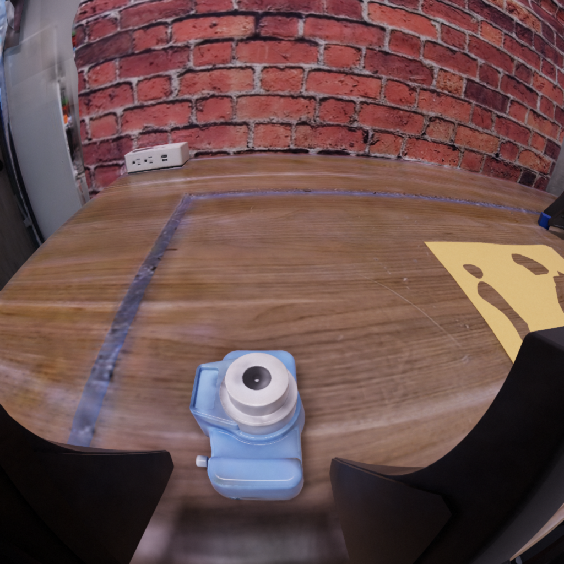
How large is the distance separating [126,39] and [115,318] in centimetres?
68.2

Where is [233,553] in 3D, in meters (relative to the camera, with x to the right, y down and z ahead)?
(-0.023, 0.126, 0.086)

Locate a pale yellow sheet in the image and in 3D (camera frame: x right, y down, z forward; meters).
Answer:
(532, 309), at (0.264, 0.029, 0.211)

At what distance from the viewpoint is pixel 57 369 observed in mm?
158

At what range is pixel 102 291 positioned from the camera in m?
0.229

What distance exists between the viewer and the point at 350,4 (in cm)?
40.6

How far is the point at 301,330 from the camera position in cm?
20.0

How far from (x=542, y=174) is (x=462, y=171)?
0.422m

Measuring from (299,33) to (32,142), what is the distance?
5.161 ft

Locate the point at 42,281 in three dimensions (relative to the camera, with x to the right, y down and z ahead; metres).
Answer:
(-0.275, -0.001, 0.239)

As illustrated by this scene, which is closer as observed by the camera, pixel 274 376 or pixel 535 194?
pixel 274 376

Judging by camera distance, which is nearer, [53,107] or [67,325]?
[67,325]

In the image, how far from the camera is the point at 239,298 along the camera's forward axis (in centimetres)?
22.6

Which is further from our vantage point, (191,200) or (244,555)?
(191,200)

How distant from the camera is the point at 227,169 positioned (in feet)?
1.699

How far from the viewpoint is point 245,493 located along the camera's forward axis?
0.316 ft

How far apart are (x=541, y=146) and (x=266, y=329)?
1113 millimetres

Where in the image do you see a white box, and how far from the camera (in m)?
[173, 156], 0.535 m

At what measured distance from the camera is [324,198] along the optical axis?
39.8 centimetres
